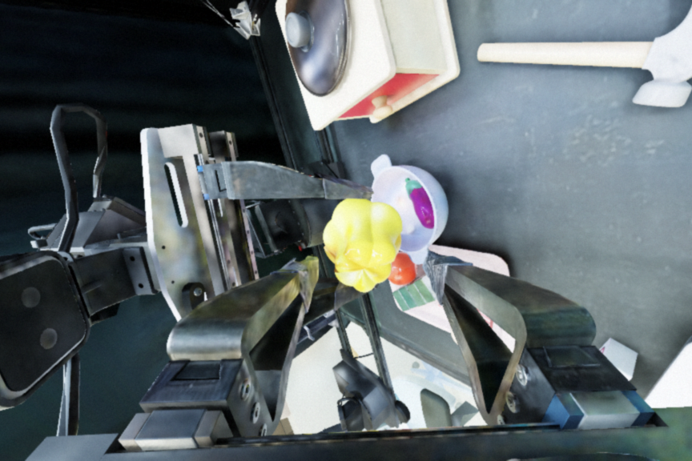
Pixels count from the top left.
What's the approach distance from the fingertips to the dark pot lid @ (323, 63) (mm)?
182 millimeters
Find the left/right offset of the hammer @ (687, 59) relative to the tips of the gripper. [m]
right: 0.194 meters
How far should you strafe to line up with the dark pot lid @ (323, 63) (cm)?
left: 4.1 centimeters
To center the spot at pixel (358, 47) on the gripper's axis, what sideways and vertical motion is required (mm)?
left: 6 millimeters; up: 117 millimeters
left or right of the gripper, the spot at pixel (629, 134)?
right
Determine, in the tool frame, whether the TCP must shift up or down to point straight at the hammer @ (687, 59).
up
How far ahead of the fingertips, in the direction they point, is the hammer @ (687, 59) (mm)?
60 millimeters
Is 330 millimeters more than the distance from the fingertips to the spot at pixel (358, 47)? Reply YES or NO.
YES
